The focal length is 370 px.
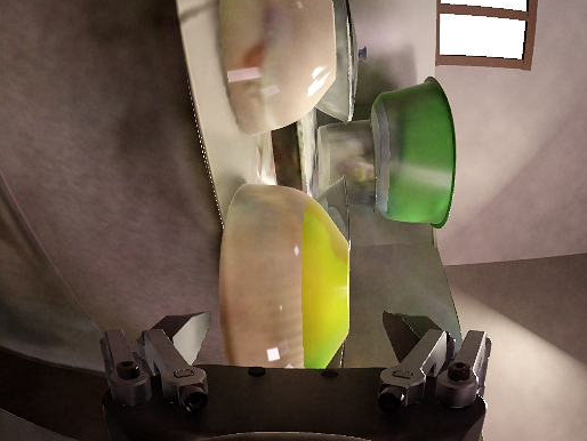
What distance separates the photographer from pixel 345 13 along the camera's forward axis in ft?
1.54

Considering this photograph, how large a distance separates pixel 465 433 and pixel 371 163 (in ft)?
2.28

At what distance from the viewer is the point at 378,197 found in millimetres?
767

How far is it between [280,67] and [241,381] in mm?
178

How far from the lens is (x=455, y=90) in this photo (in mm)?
1635

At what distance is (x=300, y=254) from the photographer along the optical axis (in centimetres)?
20.2

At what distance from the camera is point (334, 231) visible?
240 mm

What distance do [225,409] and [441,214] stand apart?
733mm

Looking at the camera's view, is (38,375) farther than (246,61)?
Yes

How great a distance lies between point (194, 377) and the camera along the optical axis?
7.9 centimetres

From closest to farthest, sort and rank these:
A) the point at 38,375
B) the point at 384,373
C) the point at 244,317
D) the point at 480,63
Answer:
1. the point at 384,373
2. the point at 244,317
3. the point at 38,375
4. the point at 480,63

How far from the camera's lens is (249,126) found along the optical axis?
24.4cm

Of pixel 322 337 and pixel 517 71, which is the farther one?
pixel 517 71

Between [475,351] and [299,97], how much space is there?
0.19 metres

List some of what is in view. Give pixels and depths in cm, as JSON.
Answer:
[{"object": "cream bowl", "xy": [283, 27], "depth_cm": 19.7}, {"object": "green container", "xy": [428, 158], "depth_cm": 66.0}, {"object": "deep bowl", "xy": [303, 303], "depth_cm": 19.5}]

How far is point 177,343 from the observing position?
0.427 feet

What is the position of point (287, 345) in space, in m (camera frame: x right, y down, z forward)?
(-0.004, 0.068, 0.193)

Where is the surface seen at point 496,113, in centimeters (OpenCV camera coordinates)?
(106.9, -55.4, 167.9)
